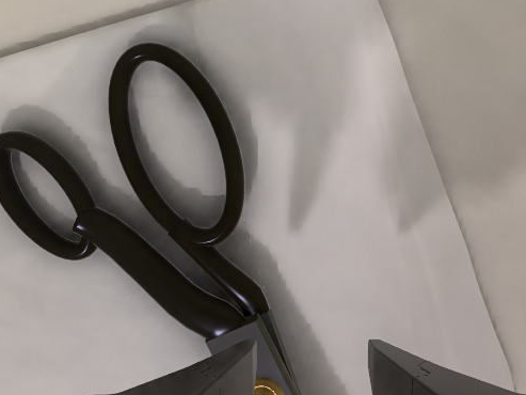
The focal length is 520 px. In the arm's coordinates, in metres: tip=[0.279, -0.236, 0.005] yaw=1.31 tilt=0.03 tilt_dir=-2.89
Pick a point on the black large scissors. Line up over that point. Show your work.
Black large scissors: at (165, 282)
Where the gripper would land: (311, 303)
Offset right in the picture ≈ -0.059 m
Offset up in the picture ≈ 0.014 m
Picture right, in the arm's axes = (cos(yaw), sin(yaw)) = (cos(1.31), sin(1.31)) = (0.258, 0.966)
Picture up, in the arm's axes = (-sin(yaw), cos(yaw)) = (-0.966, 0.258)
Move = offset right · picture right + offset up · picture up = -0.059 · (0.258, 0.966) + 0.014 · (-0.966, 0.258) = (-0.029, -0.053) m
Goal = tip + move = (0.279, -0.236) + (-0.029, -0.053) = (0.250, -0.289) m
Length of the move = √((-0.029)² + (-0.053)²) = 0.060 m
Lined up before the move (within 0.02 m)? 0.060 ≥ 0.02, so no
